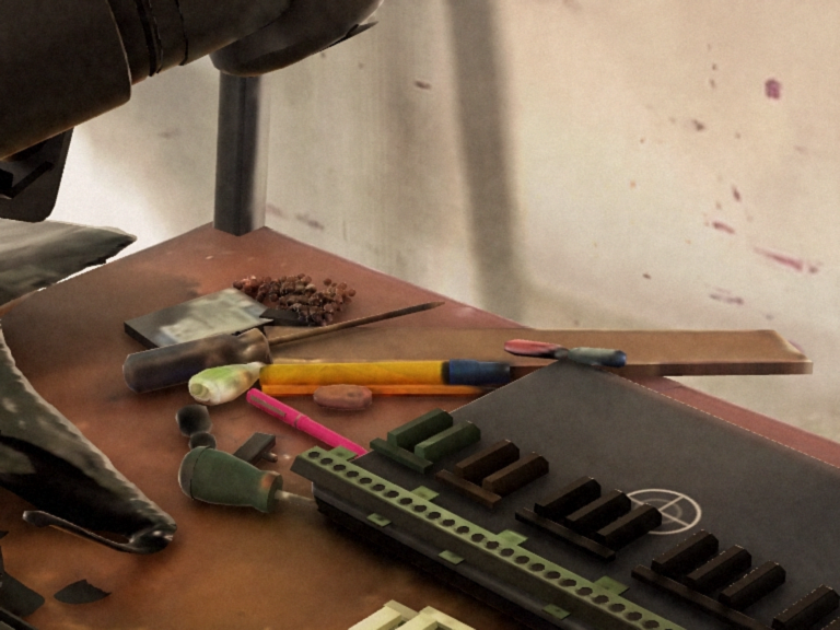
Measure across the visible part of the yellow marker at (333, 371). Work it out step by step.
Real span ≈ 13.0 cm
Opposite edges: (259, 372), (450, 371)
Span in pixels = √((450 − 259)² + (372 − 371)²) = 191 px
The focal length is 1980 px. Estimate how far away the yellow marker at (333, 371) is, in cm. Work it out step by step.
Depth = focal length × real span ÷ span in pixels = 1980 × 13.0 ÷ 191 = 134.8 cm
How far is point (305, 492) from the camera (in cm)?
123.2
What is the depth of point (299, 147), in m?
1.743
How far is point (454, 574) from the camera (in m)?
1.121
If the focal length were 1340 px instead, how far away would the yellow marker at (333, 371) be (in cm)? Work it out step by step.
Depth = focal length × real span ÷ span in pixels = 1340 × 13.0 ÷ 191 = 91.2 cm
